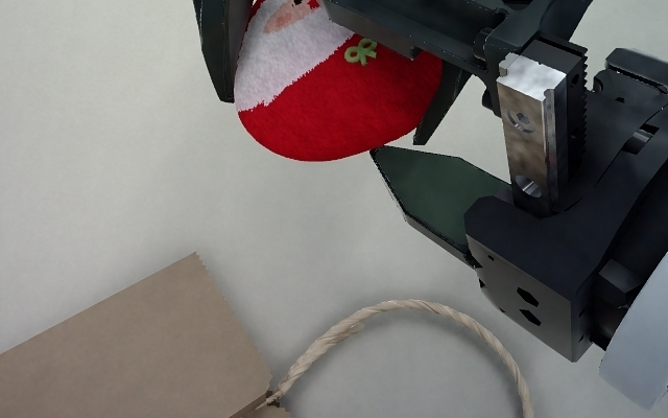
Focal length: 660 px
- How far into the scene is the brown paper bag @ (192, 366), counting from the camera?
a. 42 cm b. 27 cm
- b
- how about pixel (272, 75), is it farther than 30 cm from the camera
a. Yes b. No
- b
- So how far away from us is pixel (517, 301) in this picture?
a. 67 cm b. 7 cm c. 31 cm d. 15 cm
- d
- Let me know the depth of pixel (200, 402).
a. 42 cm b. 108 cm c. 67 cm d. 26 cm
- d
